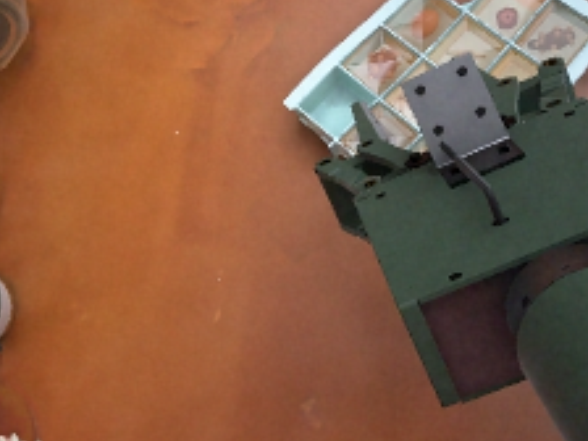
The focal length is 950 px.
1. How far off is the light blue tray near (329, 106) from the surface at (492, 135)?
~22.2 centimeters
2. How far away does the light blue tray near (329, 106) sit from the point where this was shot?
~56.7 centimeters
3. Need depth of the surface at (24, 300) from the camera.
~57.8 centimeters
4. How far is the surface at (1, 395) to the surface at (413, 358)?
~24.9 centimeters
